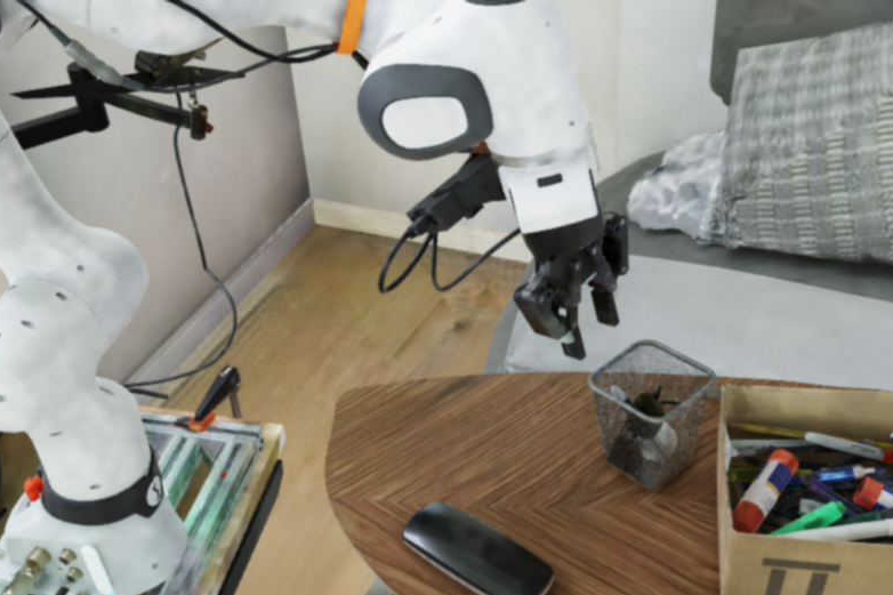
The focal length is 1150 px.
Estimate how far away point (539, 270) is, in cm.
101.1
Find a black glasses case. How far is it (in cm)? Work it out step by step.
Pixel: (508, 588)
Endpoints: (460, 583), (494, 528)
Size in the image = √((494 - 460)² + (583 - 528)²) = 65 px
True size ≈ 6.5 cm
Depth = focal length · true size / size in the image = 1150 · 6.5 / 65 = 115.0 cm
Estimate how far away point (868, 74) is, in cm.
208.0
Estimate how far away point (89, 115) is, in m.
1.584
